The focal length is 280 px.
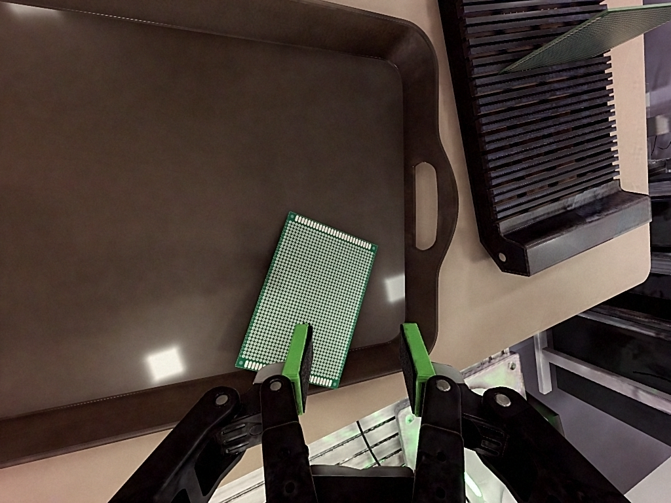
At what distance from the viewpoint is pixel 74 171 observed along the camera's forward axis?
17.9 cm

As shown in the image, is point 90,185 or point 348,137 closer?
point 90,185

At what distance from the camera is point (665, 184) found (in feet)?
3.042

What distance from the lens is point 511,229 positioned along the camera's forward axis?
0.882 ft

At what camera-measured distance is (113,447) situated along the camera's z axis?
0.204 metres

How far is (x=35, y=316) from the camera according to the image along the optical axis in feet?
0.589

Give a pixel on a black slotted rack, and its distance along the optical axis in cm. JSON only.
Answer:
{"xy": [590, 227], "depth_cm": 27.0}

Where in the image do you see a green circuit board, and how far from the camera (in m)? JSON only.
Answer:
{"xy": [605, 35], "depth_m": 0.222}

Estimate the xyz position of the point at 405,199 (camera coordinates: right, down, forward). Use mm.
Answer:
(63, -47, 256)

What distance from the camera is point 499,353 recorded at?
507 mm

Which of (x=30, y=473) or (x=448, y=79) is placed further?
(x=448, y=79)

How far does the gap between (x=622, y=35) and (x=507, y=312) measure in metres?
0.264

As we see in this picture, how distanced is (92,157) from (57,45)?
66 millimetres

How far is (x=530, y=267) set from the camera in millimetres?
249

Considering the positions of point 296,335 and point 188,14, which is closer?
point 296,335

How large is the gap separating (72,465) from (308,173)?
266 mm

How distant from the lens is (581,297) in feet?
1.158

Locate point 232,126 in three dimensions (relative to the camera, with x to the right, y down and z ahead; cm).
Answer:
(-7.5, -9.1, 20.5)

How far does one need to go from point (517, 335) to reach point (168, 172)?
0.377 meters
